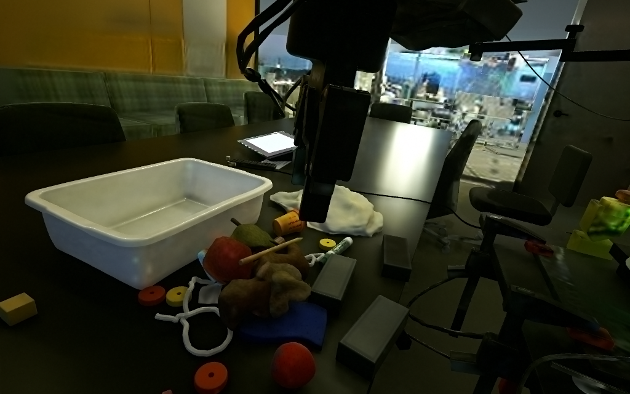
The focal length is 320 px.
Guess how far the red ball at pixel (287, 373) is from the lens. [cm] 34.0 centimetres from the camera.
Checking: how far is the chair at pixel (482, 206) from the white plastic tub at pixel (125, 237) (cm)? 203.8 centimetres
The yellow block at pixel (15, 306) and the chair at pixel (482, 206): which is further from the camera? The chair.
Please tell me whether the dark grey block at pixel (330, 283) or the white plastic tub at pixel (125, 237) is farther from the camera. It would be the dark grey block.
